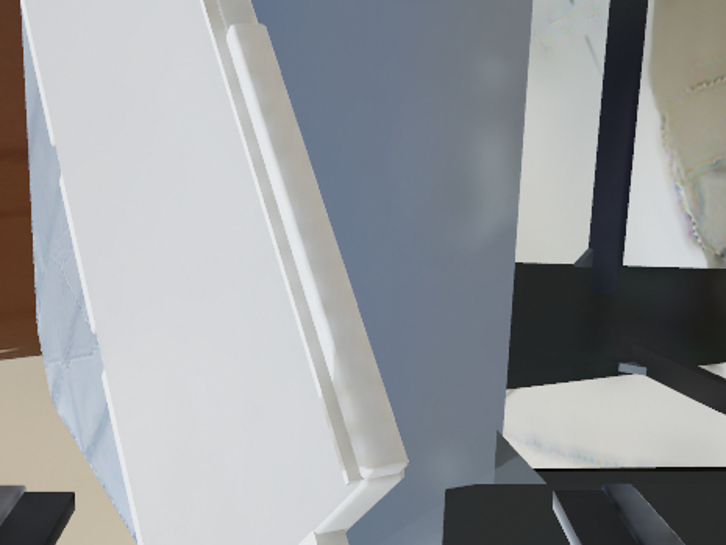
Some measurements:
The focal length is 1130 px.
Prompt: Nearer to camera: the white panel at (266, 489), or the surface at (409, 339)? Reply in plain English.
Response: That's the white panel at (266, 489).

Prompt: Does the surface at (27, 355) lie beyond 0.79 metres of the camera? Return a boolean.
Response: True

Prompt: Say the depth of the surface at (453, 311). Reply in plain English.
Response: The camera is 0.30 metres from the surface at (453, 311).

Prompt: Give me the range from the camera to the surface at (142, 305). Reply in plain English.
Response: Somewhere near 0.32 metres.

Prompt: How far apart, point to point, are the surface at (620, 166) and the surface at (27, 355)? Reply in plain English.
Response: Close to 0.97 metres.

